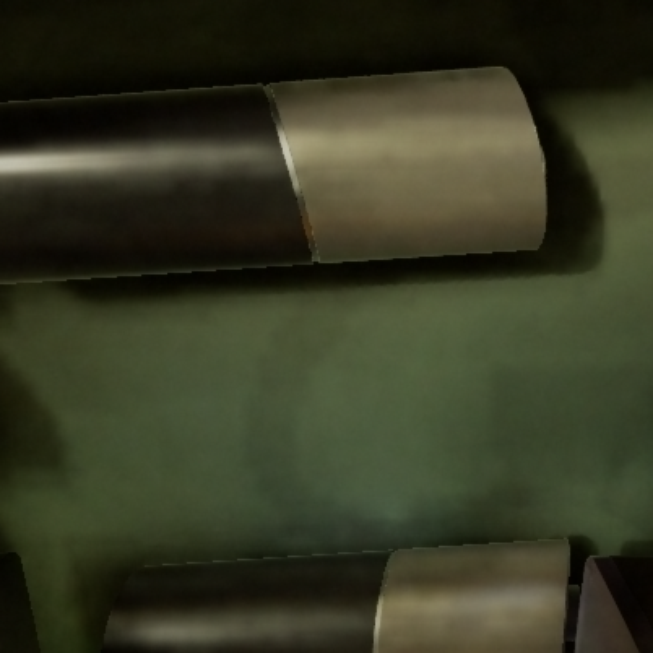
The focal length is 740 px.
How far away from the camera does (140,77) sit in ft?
0.23

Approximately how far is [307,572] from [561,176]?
0.05 metres

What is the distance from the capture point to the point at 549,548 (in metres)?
0.07

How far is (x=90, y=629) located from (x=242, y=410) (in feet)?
0.11

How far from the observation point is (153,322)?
78 mm

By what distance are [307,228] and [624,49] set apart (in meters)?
0.03

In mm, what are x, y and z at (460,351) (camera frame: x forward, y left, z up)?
(76, -14, -3)

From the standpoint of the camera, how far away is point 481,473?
0.262ft

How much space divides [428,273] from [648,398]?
27 mm

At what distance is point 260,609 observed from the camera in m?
0.07

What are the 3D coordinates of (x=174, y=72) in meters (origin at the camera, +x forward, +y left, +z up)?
(0.071, 0.014, 0.023)

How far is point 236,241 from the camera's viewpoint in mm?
63

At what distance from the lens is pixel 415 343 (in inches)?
3.00

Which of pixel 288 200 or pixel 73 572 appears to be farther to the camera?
pixel 73 572

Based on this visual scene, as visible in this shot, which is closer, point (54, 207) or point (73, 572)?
point (54, 207)

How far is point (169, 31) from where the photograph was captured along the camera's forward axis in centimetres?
7.0

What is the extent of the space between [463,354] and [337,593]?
0.090 ft

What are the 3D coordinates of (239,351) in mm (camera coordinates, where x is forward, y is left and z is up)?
(78, 9, -3)

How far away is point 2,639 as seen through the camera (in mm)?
70

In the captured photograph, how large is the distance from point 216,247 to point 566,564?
0.05 metres
